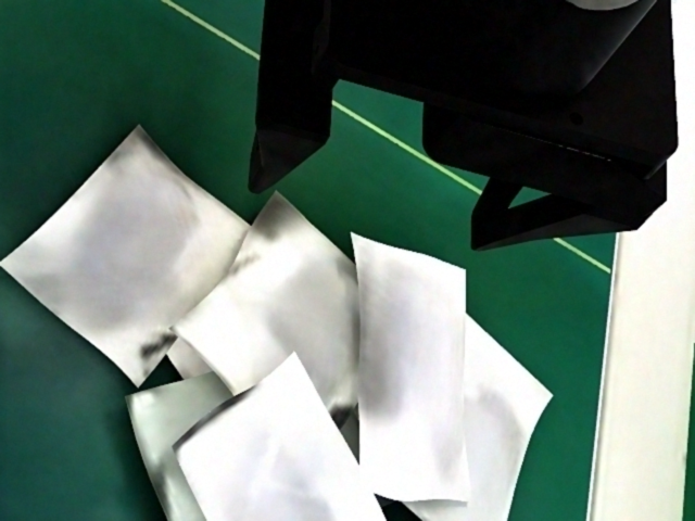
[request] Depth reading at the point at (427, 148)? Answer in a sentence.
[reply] By my estimate, the point at (427, 148) is 555 mm from the camera.
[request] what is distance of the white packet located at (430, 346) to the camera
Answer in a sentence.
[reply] The white packet located at (430, 346) is at a depth of 678 mm.
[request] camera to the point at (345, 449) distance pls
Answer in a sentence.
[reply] The distance between the lens and the point at (345, 449) is 635 mm.
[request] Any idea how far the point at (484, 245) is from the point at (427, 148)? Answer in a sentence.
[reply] The Euclidean distance from the point at (484, 245) to the point at (427, 148) measures 84 mm.
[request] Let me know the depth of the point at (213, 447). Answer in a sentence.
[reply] The depth of the point at (213, 447) is 601 mm.
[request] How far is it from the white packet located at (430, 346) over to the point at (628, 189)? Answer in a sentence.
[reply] The actual distance between the white packet located at (430, 346) and the point at (628, 189) is close to 131 mm.
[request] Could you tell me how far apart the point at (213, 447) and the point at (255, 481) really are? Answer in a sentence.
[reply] Measured point to point, the point at (213, 447) and the point at (255, 481) are 17 mm apart.
